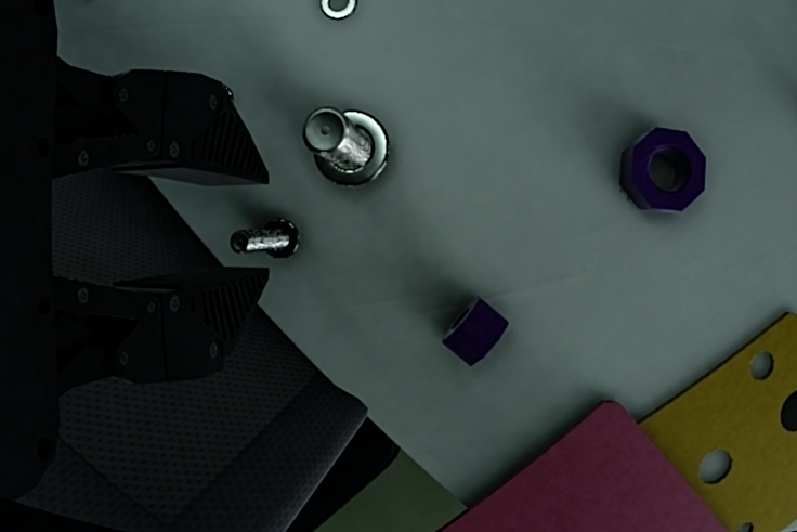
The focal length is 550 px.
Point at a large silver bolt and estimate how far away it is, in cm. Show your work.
Position in the image: (355, 144)
Endpoints: (321, 156), (352, 121)
Apparent size = √((352 − 321)² + (156 − 121)²) = 47 px
Real size ≈ 1.9 cm
Distance = focal length × real size / apparent size = 550 × 1.9 / 47 = 22.2 cm
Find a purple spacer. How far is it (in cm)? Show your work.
Position in the image: (470, 324)
Endpoints: (456, 355), (494, 308)
Apparent size = √((494 − 456)² + (355 − 308)²) = 60 px
Real size ≈ 2.8 cm
Distance = focal length × real size / apparent size = 550 × 2.8 / 60 = 25.7 cm
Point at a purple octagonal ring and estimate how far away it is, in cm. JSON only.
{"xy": [689, 154], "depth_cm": 24.3}
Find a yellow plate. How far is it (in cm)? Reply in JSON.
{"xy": [749, 412], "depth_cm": 25.9}
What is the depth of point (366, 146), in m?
0.247
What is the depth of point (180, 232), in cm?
31.5
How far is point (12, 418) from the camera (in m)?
0.061
